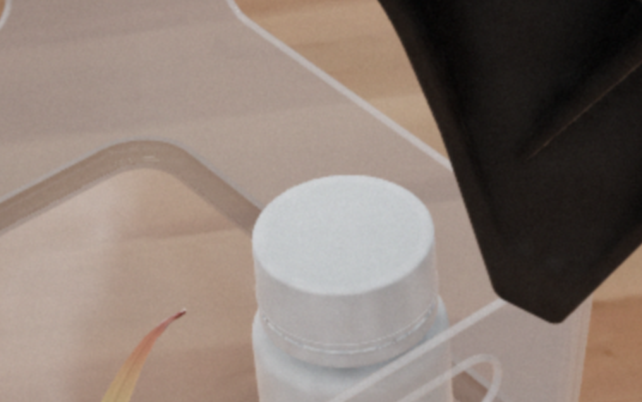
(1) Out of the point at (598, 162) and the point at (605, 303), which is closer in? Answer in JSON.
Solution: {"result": "point at (598, 162)"}
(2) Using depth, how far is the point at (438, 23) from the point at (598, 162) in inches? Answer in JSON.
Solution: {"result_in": 1.3}
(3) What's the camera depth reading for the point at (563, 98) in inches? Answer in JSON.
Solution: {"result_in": 13.7}
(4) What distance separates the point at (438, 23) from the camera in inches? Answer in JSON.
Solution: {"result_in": 13.6}
